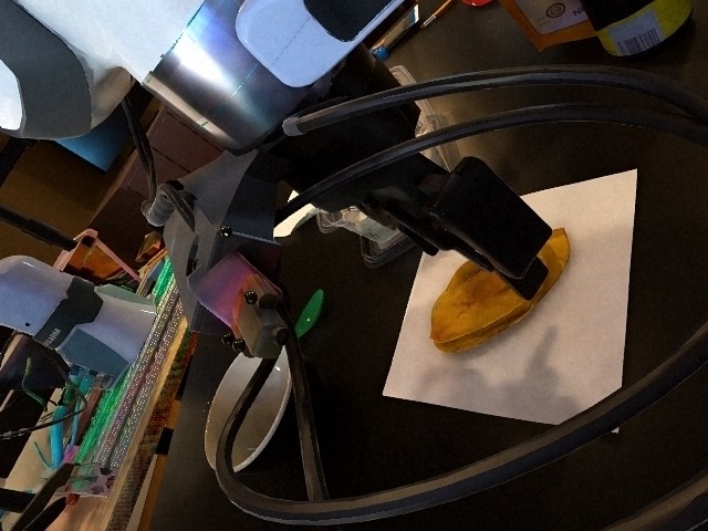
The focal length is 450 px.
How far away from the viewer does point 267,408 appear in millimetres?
415

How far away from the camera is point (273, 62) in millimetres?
158

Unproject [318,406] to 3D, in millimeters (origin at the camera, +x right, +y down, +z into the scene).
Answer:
(-28, 111, 352)

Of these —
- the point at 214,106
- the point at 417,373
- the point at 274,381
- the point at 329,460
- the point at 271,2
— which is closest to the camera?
the point at 271,2

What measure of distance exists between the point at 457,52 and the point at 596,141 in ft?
0.92

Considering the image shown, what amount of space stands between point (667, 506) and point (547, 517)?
0.20 metres

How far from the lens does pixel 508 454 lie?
0.08m

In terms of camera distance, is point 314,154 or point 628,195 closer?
point 314,154

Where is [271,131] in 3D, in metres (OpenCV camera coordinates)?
(-0.033, -0.053, 0.176)

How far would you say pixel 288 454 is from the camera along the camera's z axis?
1.097 feet

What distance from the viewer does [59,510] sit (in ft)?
2.12

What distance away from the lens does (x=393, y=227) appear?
1.001 ft

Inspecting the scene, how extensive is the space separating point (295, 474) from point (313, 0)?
0.35m

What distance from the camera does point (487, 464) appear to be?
8.0 centimetres

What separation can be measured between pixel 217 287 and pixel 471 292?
0.696ft

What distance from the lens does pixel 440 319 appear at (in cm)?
32.2

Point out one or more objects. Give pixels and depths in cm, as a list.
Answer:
- green plastic spoon [318,300]: 47.3 cm

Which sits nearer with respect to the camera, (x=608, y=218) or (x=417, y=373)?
(x=608, y=218)
